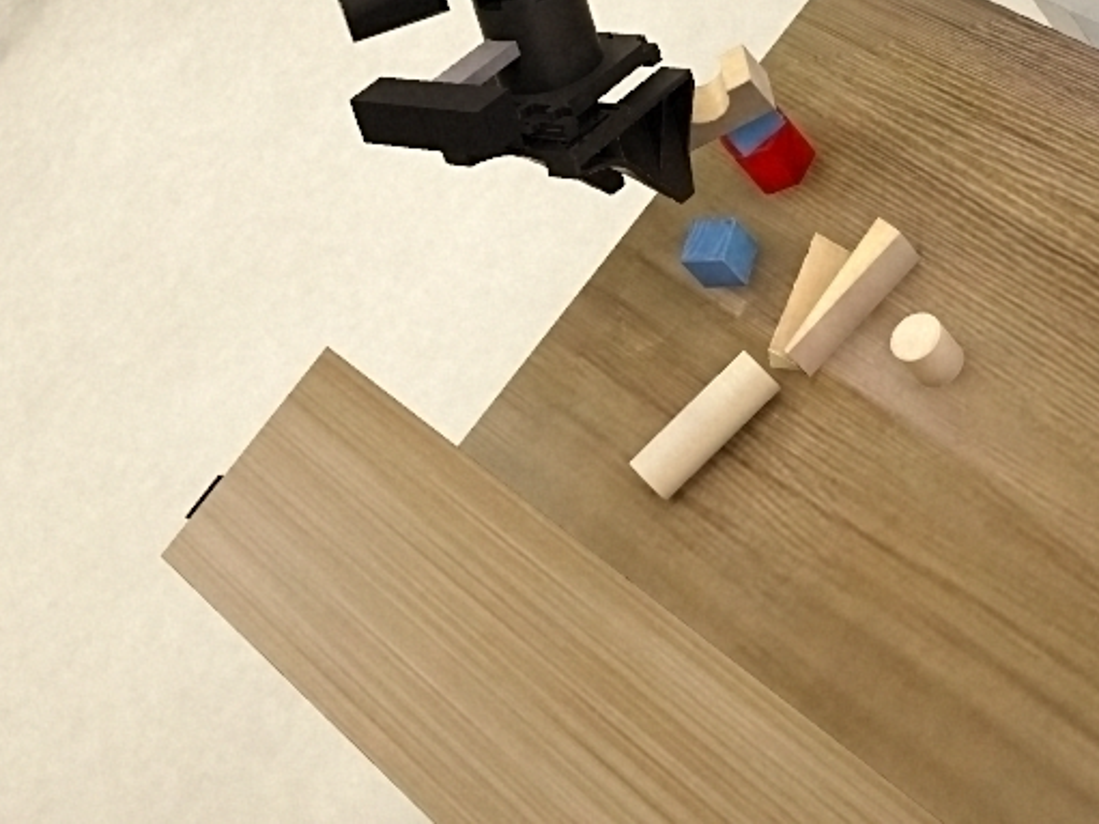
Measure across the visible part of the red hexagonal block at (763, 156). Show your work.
Real size ~ 3.7 cm
Endpoints: (746, 172), (796, 129)
Size in pixels = sqrt((796 - 746)**2 + (172 - 129)**2) = 66 px
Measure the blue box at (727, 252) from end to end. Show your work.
Real size ~ 4.4 cm
Endpoints: (682, 252), (756, 252)
Size in pixels = 756 - 682 = 74 px
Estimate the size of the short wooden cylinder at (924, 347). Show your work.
Real size ~ 4.1 cm
Endpoints: (901, 320), (952, 378)
Size in pixels = sqrt((952 - 901)**2 + (378 - 320)**2) = 77 px
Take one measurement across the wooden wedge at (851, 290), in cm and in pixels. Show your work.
Real size ~ 9.1 cm
Endpoints: (791, 359), (902, 234)
Size in pixels = sqrt((902 - 791)**2 + (359 - 234)**2) = 167 px
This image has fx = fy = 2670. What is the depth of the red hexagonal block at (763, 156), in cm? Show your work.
Depth = focal length * real size / size in pixels = 2670 * 3.7 / 66 = 149.7 cm
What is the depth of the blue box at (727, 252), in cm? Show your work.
Depth = focal length * real size / size in pixels = 2670 * 4.4 / 74 = 158.8 cm
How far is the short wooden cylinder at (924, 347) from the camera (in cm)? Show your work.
Depth = focal length * real size / size in pixels = 2670 * 4.1 / 77 = 142.2 cm
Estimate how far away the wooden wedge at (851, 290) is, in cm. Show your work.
Depth = focal length * real size / size in pixels = 2670 * 9.1 / 167 = 145.5 cm
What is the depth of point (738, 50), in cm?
149.3
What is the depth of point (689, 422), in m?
1.464
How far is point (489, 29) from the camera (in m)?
1.358
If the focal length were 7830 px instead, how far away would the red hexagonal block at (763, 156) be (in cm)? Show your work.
Depth = focal length * real size / size in pixels = 7830 * 3.7 / 66 = 439.0 cm
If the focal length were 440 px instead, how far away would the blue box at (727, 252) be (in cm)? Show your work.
Depth = focal length * real size / size in pixels = 440 * 4.4 / 74 = 26.2 cm
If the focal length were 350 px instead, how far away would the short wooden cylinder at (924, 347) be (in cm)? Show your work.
Depth = focal length * real size / size in pixels = 350 * 4.1 / 77 = 18.6 cm
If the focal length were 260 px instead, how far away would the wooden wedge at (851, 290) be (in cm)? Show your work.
Depth = focal length * real size / size in pixels = 260 * 9.1 / 167 = 14.2 cm
